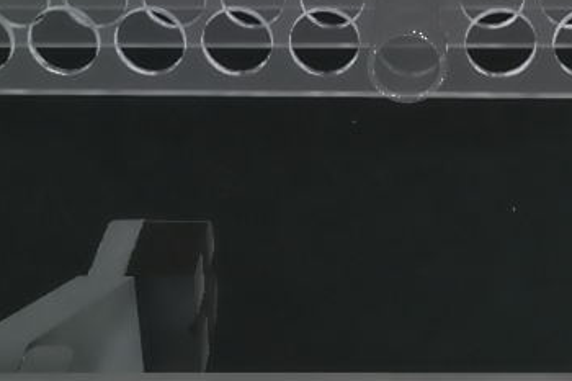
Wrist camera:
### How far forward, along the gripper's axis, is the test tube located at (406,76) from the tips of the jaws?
2.7 inches

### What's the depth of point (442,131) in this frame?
15.9 inches

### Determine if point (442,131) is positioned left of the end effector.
No

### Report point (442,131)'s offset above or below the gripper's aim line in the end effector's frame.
3.3 inches down

